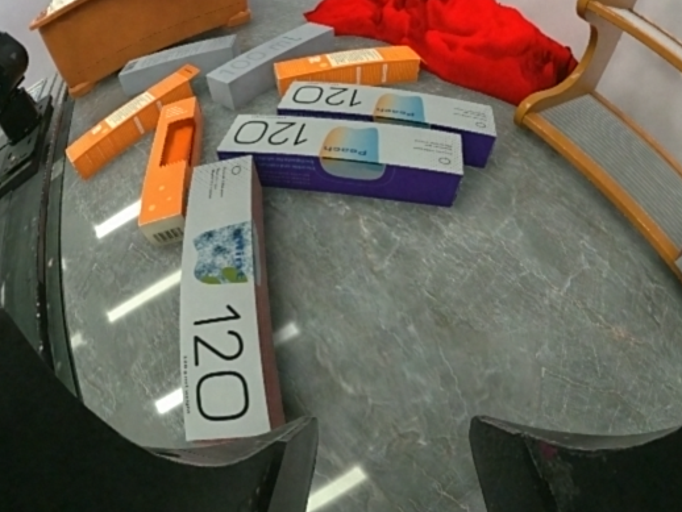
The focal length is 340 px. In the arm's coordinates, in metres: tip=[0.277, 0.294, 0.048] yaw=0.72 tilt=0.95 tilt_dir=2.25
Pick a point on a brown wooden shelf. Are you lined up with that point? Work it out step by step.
Brown wooden shelf: pixel (585, 136)
Where the gripper would land if lowered straight down: (378, 422)
Error right in the image ≈ 0.223 m
Error up in the image ≈ 0.256 m
Image right, in the arm's axes = (cos(yaw), sin(yaw)) = (cos(0.72), sin(0.72)) = (0.752, 0.659)
Image up, in the arm's axes = (-sin(yaw), cos(yaw)) = (-0.659, 0.752)
Move = error right × image right + error up × image up = 0.223 × (0.752, 0.659) + 0.256 × (-0.659, 0.752) = (-0.001, 0.339) m
Goal = tip + move = (0.277, 0.294) + (-0.001, 0.339) = (0.276, 0.633) m
Distance to move = √((-0.001)² + 0.339²) = 0.339 m
Lined up (within 0.02 m)? 0.339 ≥ 0.02, so no
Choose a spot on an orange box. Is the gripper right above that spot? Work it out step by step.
Orange box: pixel (166, 171)
Where the gripper would land if lowered straight down: (378, 422)
Error right in the image ≈ -0.172 m
Error up in the image ≈ 0.167 m
Image right, in the arm's axes = (cos(yaw), sin(yaw)) = (cos(0.72), sin(0.72)) = (0.752, 0.659)
Image up, in the arm's axes = (-sin(yaw), cos(yaw)) = (-0.659, 0.752)
Move = error right × image right + error up × image up = -0.172 × (0.752, 0.659) + 0.167 × (-0.659, 0.752) = (-0.239, 0.012) m
Goal = tip + move = (0.277, 0.294) + (-0.239, 0.012) = (0.038, 0.306) m
Distance to move = √((-0.239)² + 0.012²) = 0.239 m
Lined up (within 0.02 m)? 0.239 ≥ 0.02, so no
